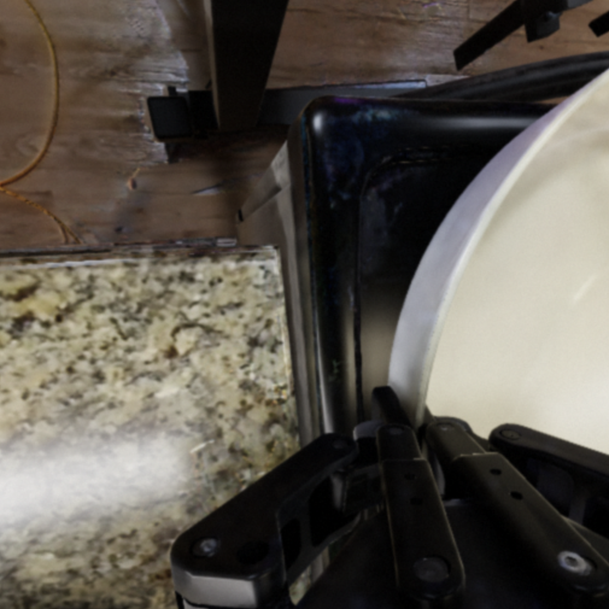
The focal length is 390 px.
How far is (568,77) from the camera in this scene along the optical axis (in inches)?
10.56

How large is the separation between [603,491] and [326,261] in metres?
0.134

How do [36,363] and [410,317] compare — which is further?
[36,363]

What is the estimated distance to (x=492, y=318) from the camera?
0.632 feet

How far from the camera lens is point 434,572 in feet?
0.199

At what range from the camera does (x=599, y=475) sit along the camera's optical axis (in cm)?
8.9

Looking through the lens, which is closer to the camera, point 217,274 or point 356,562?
point 356,562

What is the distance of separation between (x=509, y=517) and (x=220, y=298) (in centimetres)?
19.7

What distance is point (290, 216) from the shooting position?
22.9 centimetres

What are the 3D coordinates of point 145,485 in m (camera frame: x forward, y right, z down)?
(0.250, -0.101, 0.118)

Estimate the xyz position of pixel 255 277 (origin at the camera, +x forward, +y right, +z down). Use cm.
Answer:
(24.3, -2.9, -1.4)

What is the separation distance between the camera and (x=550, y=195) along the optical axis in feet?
0.629

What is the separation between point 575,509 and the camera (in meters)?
0.094

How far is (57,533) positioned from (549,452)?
0.932 ft

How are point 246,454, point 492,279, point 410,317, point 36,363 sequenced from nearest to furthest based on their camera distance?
point 410,317 < point 492,279 < point 36,363 < point 246,454

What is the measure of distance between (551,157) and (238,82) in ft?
1.934

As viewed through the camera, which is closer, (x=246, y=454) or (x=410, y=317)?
(x=410, y=317)

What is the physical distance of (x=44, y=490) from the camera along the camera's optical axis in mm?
239

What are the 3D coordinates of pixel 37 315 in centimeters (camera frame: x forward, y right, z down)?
(22.5, -14.2, 0.8)

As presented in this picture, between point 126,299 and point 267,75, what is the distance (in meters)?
0.545

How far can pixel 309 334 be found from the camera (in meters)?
0.210

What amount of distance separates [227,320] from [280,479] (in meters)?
0.155

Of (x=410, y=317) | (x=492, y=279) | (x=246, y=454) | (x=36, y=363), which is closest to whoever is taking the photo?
(x=410, y=317)
